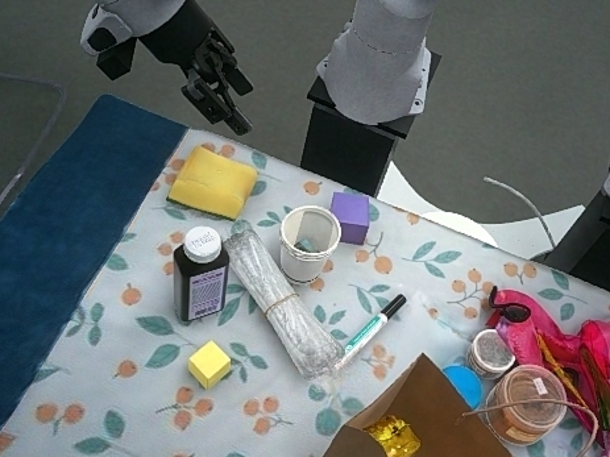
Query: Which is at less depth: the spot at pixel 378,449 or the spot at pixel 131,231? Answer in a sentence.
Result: From the camera's viewpoint, the closer of the spot at pixel 378,449 and the spot at pixel 131,231 is the spot at pixel 378,449.
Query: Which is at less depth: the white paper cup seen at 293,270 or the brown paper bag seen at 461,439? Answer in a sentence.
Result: From the camera's viewpoint, the closer of the white paper cup seen at 293,270 and the brown paper bag seen at 461,439 is the brown paper bag.
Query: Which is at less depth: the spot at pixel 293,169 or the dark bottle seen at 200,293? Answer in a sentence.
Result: From the camera's viewpoint, the closer of the spot at pixel 293,169 and the dark bottle seen at 200,293 is the dark bottle seen at 200,293.
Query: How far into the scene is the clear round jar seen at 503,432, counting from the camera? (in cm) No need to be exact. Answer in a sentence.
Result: From the lens, the clear round jar seen at 503,432 is about 93 cm away.
